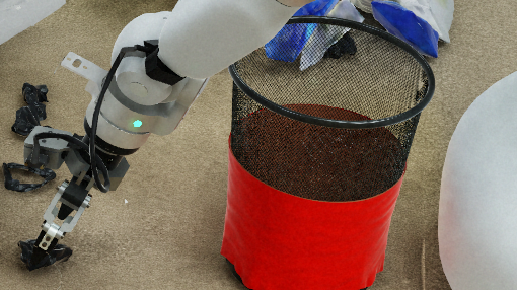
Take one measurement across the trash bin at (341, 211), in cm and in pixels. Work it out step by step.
Actual size: about 20.4 cm
Opposite edges: (229, 136), (401, 186)
Size in pixels = sqrt((401 - 229)^2 + (186 - 136)^2) = 179 px
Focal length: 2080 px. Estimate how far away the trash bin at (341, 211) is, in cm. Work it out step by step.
Depth = focal length * actual size / size in pixels = 2080 * 20.4 / 179 = 237.1 cm
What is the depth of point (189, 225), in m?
2.522
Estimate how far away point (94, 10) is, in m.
2.932
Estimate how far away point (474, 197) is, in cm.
234.9
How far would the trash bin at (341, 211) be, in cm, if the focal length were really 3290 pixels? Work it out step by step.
Depth = focal length * actual size / size in pixels = 3290 * 20.4 / 179 = 374.9 cm
